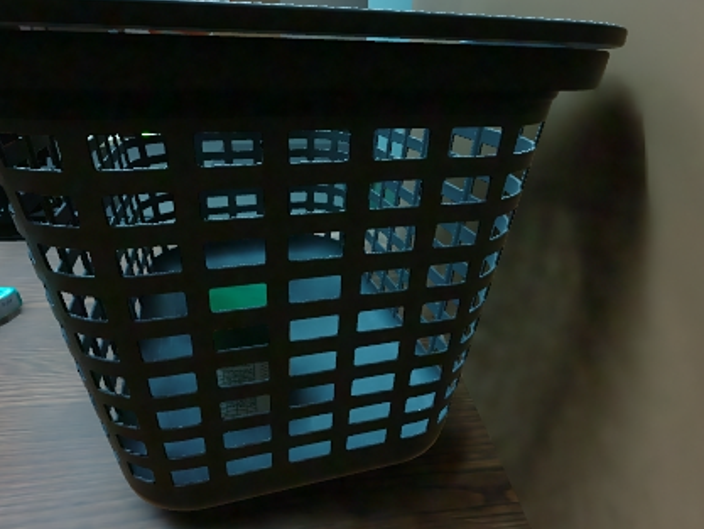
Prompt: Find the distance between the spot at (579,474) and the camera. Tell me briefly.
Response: Somewhere near 24.6 centimeters.

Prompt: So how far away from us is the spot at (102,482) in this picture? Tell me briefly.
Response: It's roughly 29.7 centimeters from the lens.

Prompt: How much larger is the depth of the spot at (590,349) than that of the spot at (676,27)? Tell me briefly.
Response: 5.6 centimeters, approximately.

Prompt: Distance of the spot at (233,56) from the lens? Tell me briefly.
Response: Its depth is about 13.2 centimeters.

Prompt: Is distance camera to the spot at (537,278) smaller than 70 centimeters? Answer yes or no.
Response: Yes.

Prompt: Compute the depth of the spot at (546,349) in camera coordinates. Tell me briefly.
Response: I'd estimate 28.6 centimeters.

